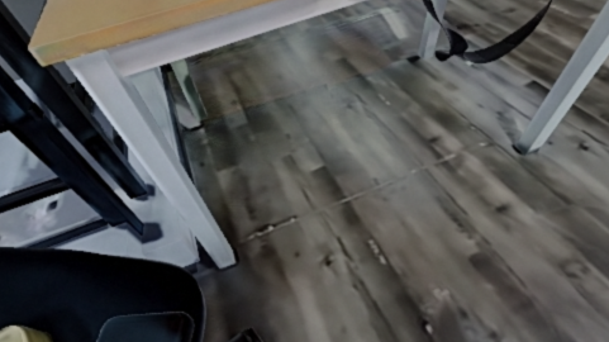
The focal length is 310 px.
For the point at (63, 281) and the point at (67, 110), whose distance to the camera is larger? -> The point at (67, 110)
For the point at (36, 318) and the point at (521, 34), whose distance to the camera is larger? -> The point at (521, 34)
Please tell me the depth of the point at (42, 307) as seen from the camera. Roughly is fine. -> 47 centimeters
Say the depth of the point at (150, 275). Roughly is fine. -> 49 centimeters
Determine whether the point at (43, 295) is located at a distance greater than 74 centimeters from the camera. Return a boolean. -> False
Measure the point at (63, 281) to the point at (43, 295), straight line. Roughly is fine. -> 3 centimeters
